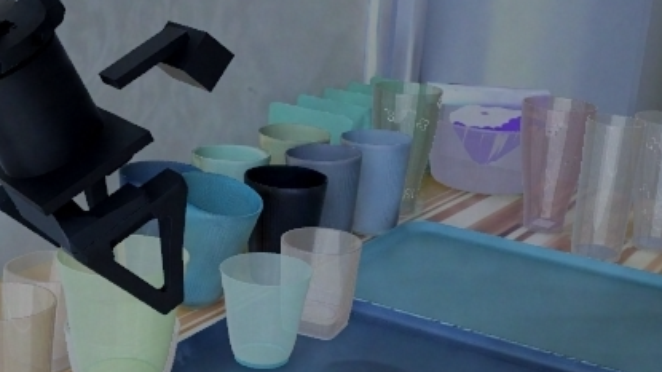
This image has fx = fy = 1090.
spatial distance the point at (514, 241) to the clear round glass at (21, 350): 23.6 inches
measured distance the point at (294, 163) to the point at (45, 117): 22.8 inches
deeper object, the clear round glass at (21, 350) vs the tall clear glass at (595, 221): the tall clear glass
